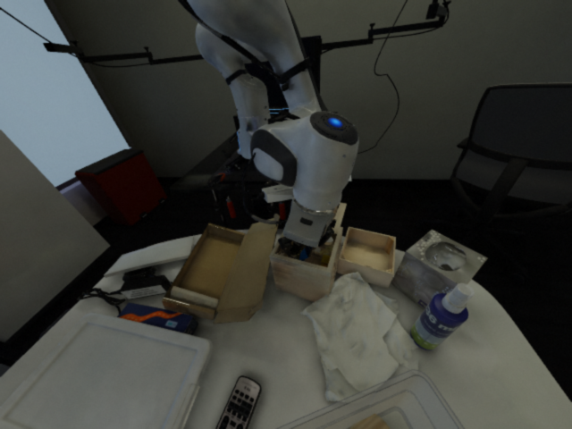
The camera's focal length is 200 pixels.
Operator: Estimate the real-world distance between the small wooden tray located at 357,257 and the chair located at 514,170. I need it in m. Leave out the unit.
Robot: 0.950
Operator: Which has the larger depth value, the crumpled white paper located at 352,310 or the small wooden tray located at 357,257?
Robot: small wooden tray
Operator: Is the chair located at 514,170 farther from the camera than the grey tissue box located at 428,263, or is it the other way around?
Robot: chair
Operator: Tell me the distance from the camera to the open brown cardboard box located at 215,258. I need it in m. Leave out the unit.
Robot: 0.617
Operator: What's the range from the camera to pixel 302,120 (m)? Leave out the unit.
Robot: 0.286
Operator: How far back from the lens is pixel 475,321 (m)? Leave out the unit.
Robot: 0.446
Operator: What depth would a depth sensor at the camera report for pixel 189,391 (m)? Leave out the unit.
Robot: 0.353
